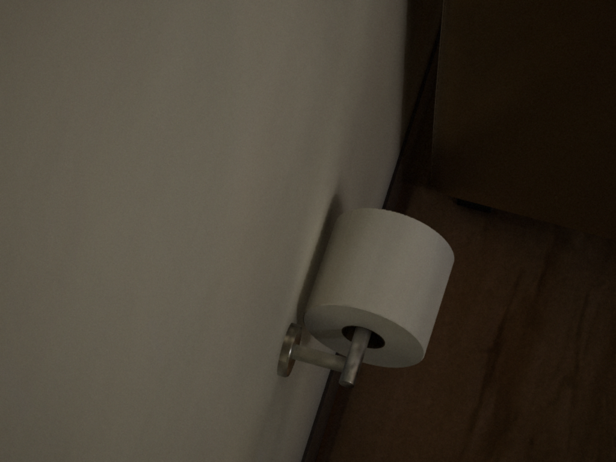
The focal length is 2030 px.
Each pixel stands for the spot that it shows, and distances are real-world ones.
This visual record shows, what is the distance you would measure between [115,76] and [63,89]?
3.45 inches

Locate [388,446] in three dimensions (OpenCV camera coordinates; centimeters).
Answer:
(9.2, 24.6, 231.7)

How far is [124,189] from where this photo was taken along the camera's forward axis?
3.576ft

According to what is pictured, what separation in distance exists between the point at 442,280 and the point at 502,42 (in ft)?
0.97

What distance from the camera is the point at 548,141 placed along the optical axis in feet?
7.15

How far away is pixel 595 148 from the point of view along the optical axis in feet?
7.10

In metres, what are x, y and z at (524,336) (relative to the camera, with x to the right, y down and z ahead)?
(0.254, 0.124, 2.379)

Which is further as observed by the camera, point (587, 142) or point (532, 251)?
point (532, 251)

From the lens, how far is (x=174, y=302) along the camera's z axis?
4.267ft

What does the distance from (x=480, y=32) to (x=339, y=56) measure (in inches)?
13.48

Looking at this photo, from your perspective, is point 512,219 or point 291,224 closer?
point 291,224

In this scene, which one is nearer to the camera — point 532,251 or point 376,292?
point 376,292

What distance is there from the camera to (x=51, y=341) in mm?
1021

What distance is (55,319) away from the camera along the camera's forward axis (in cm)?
101.6

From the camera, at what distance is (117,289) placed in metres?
1.13

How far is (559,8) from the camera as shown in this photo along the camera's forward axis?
1.95 m

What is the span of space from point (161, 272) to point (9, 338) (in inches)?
11.78

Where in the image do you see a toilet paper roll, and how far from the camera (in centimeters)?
(370, 266), 183.3 centimeters
